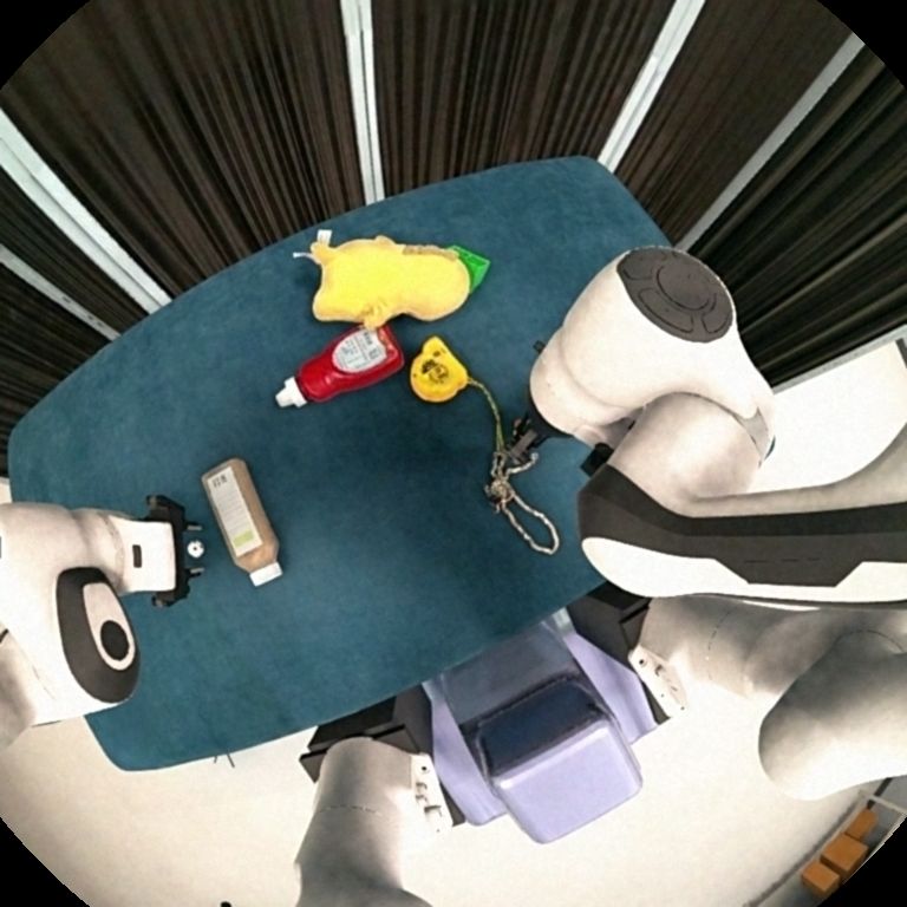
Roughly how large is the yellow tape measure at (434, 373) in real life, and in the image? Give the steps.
Physical size ≈ 6.9 cm
Edge pixels: (414, 391), (454, 356)
Size in the image = √((454 − 414)² + (391 − 356)²) = 53 px
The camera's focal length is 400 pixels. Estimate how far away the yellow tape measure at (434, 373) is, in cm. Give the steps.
Depth = focal length × physical size ÷ size in the image = 400 × 6.9 ÷ 53 = 52.1 cm
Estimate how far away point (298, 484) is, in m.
0.507
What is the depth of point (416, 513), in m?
0.512
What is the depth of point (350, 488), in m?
0.511
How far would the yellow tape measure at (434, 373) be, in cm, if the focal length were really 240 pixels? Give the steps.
Depth = focal length × physical size ÷ size in the image = 240 × 6.9 ÷ 53 = 31.2 cm
